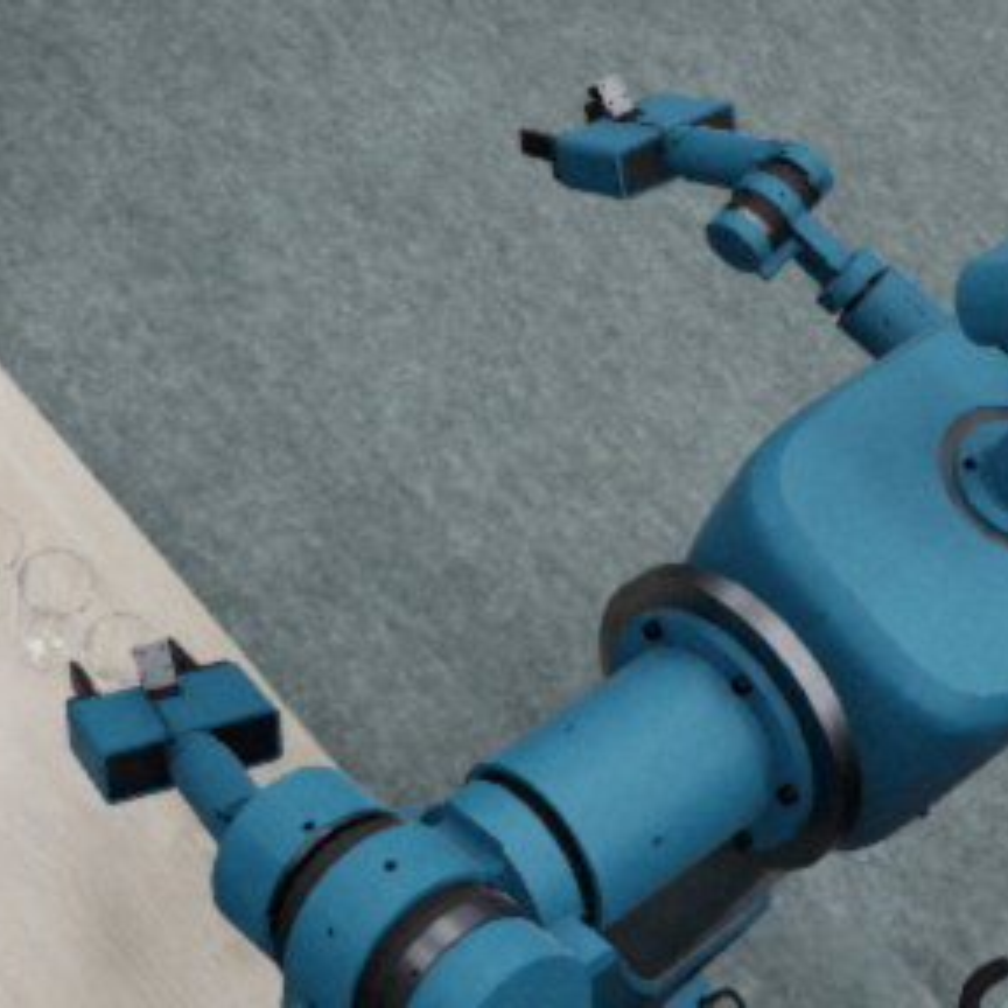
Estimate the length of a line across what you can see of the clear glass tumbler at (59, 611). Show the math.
True size ≈ 6.0 cm
Opposite edges: (14, 602), (86, 617)
Size in pixels = sqrt((86 - 14)^2 + (617 - 602)^2) = 74 px
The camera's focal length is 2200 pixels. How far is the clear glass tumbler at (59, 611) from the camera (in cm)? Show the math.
Depth = focal length * true size / size in pixels = 2200 * 6.0 / 74 = 178.4 cm
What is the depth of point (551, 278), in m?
2.98
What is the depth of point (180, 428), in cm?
270.6
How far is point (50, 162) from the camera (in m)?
2.85
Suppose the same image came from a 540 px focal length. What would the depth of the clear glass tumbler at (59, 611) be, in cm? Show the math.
Depth = focal length * true size / size in pixels = 540 * 6.0 / 74 = 43.8 cm
